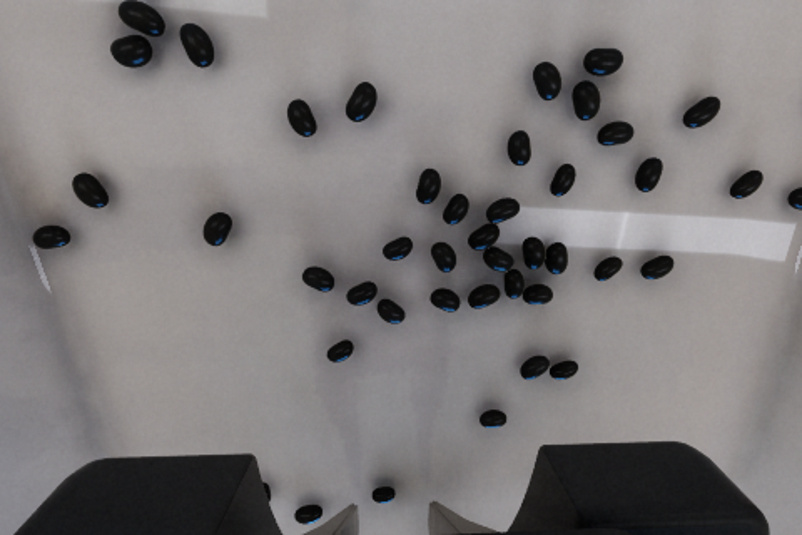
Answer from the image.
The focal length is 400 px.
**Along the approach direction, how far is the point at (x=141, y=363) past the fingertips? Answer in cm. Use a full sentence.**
Ignoring sideways offset, the point at (x=141, y=363) is ahead of the fingertips along the approach axis by 0.6cm.

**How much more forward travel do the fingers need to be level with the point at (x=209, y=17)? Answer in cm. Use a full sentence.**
Ignoring sideways offset, the point at (x=209, y=17) is ahead of the fingertips along the approach axis by 0.7cm.

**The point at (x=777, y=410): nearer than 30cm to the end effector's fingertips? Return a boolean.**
true

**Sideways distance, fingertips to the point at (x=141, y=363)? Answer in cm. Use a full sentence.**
The horizontal offset in the image from the tool tip to the point at (x=141, y=363) is 7.7cm to the left.

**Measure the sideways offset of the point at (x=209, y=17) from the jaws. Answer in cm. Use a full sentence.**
The sideways correction needed to align the end effector with the point at (x=209, y=17) is 4.2cm to the left.

